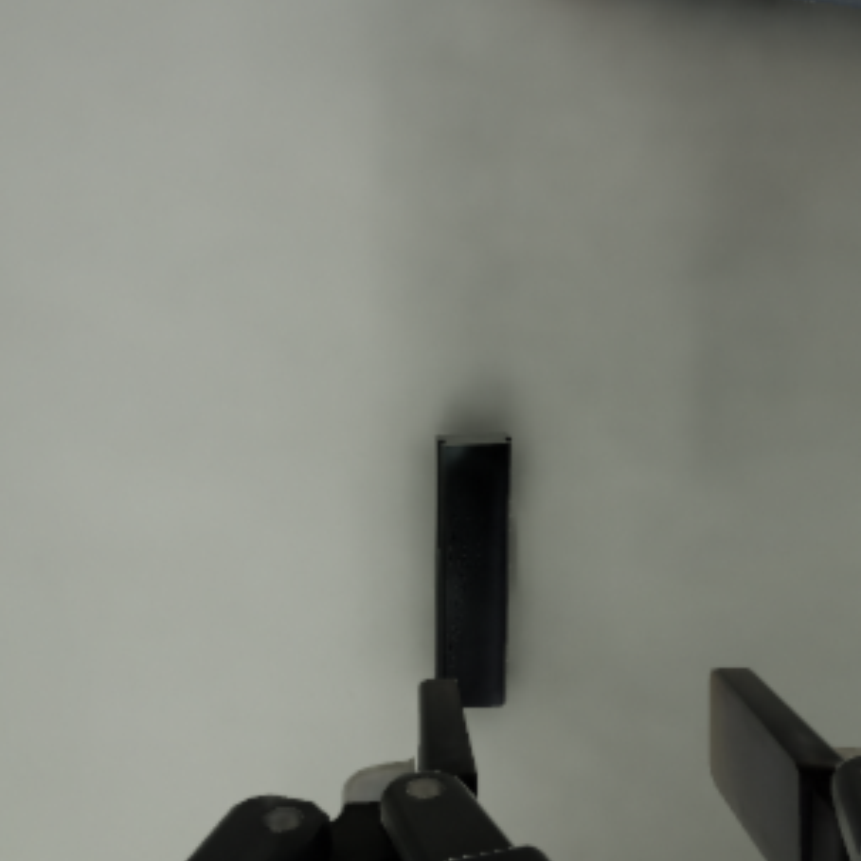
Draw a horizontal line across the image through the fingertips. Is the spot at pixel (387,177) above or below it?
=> above
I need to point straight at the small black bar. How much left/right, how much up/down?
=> 1.3 centimetres left / 2.4 centimetres up
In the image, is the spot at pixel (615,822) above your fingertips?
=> no
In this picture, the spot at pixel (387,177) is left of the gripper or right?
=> left
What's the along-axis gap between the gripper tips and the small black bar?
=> ~5.9 centimetres
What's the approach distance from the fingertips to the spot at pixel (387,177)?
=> ~7.6 centimetres
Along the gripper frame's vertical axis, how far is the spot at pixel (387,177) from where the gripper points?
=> 10.5 centimetres up
